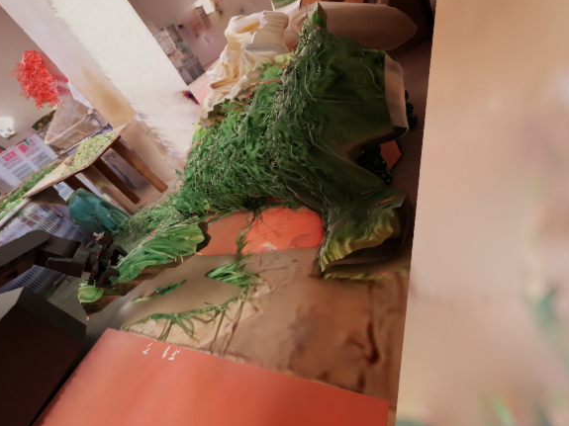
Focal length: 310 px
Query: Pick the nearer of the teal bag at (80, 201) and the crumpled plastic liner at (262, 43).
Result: The crumpled plastic liner.
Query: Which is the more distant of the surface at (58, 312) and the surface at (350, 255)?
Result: The surface at (58, 312).
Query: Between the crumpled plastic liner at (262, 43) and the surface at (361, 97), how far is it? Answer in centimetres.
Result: 52.4 centimetres.
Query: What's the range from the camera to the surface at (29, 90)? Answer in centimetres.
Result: 145.6 centimetres.
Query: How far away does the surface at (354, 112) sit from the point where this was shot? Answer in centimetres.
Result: 64.8 centimetres.
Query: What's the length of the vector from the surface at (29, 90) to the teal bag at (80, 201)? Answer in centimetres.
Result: 59.5 centimetres.
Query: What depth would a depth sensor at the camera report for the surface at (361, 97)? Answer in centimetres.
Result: 64.0 centimetres.
